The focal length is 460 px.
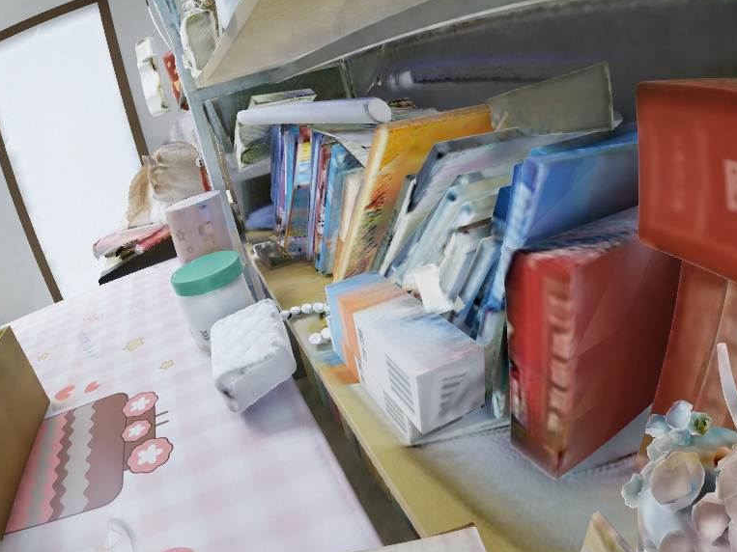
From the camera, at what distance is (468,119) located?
287 mm

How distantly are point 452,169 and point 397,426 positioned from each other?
6.68 inches

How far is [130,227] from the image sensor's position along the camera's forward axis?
1005mm

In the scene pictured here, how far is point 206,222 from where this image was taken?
58.1 cm

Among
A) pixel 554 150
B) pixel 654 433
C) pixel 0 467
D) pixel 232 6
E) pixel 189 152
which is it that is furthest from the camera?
pixel 189 152

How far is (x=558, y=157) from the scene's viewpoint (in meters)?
0.175

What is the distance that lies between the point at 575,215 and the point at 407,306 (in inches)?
5.02

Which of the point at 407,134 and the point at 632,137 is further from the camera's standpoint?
the point at 407,134

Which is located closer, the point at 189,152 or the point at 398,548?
the point at 398,548

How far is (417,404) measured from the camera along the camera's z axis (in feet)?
0.760

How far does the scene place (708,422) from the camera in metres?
0.093

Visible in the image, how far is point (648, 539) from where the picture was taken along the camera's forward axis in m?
0.094

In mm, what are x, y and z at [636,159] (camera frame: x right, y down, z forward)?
(134, -60, 197)

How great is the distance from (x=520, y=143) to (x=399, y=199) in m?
0.089

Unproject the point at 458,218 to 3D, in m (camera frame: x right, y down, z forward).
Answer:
(0.050, -0.032, 0.250)

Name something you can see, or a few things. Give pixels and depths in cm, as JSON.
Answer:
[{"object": "shelf book", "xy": [337, 169], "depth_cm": 38.0}, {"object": "medicine carton", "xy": [382, 313], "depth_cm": 29.2}, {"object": "white quilted block", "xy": [245, 336], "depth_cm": 41.9}]

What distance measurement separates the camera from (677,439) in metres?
0.099

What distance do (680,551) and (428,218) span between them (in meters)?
0.238
